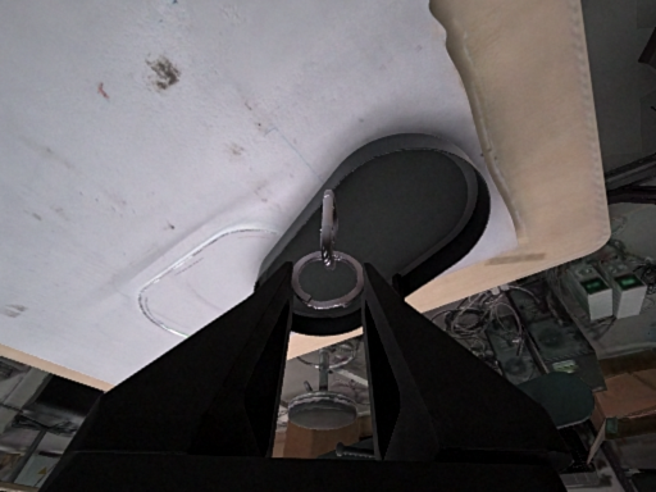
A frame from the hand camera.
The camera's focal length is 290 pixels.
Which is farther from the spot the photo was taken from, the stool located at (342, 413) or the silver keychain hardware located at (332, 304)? The stool is further.
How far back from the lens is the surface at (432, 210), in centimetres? Depth: 29.0 cm.
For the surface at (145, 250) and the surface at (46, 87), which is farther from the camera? The surface at (145, 250).
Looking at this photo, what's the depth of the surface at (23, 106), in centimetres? Estimated at 23.8 cm.
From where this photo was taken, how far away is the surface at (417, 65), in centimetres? The camera is 21.1 cm from the surface at (417, 65).
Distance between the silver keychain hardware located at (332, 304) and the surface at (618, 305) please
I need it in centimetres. My estimate is 157.6 cm.
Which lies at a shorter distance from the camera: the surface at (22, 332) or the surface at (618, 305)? Closer: the surface at (22, 332)
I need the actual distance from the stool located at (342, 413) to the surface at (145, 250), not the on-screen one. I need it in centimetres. Roughly 113.8 cm in a straight line.
